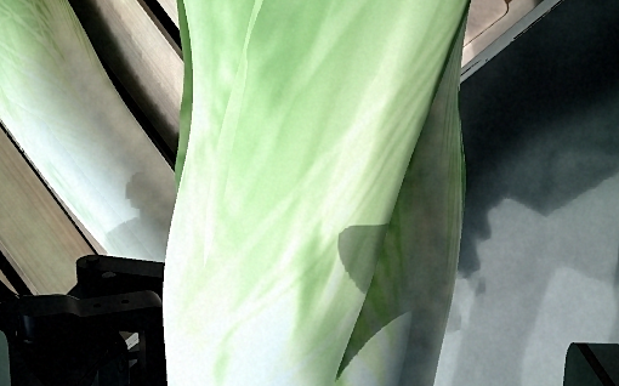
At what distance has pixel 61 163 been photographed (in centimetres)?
59.0

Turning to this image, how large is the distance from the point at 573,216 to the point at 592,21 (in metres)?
0.184

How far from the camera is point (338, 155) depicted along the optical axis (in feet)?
0.594

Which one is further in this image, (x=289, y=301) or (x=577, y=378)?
(x=289, y=301)

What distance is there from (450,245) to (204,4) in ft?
0.262

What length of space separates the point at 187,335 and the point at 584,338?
721 mm

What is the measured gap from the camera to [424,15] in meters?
0.164

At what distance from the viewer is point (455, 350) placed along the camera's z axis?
39.50 inches

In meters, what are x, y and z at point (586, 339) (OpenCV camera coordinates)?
(0.261, 0.137, 0.876)

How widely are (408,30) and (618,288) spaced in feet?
2.433

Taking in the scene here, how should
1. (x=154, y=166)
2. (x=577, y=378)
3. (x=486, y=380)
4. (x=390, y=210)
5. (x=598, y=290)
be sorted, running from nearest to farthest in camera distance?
(x=577, y=378)
(x=390, y=210)
(x=154, y=166)
(x=598, y=290)
(x=486, y=380)

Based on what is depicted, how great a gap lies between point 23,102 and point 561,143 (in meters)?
0.521

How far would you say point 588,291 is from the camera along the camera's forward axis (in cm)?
87.4

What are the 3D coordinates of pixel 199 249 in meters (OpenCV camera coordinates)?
(-0.025, 0.013, 0.217)

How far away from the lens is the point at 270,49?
190 millimetres

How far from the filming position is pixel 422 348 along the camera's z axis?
0.223 metres

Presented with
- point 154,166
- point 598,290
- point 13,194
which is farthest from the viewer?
point 598,290

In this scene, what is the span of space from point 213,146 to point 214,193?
1.1 cm

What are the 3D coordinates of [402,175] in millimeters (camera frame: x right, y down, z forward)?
(18, -3, 179)

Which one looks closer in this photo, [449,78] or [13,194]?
[449,78]

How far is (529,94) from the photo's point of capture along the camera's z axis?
926 millimetres

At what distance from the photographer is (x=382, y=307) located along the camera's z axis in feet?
0.686

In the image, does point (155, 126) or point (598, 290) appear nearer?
point (155, 126)
